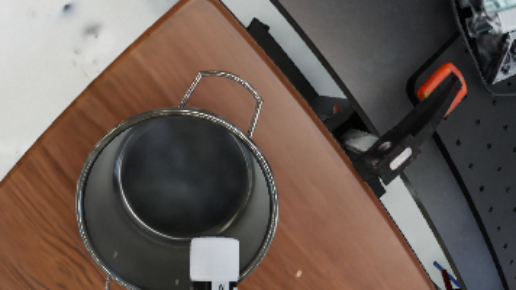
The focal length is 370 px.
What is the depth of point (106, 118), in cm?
22.7
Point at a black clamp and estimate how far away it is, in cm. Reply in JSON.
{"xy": [399, 155], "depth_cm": 20.6}
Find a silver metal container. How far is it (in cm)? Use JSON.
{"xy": [176, 192], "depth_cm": 23.3}
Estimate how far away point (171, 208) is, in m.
0.235
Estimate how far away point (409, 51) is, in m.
0.237
